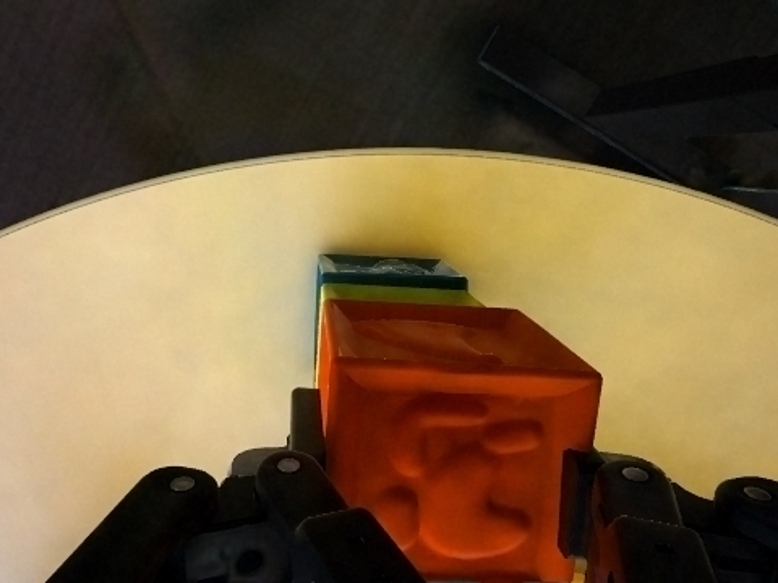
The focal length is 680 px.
need the TCP aimed at the blue cube at 362,264, camera frame up or down?
Answer:
Up.
How far must I translate sideways so my jaws align with the blue cube at 362,264? Report lengths in cm.
Answer:
Left: 0.5 centimetres.
In gripper-forward terms, how far away is the blue cube at 362,264 from the tips? Report lengths in cm.
Answer:
13.1 centimetres.
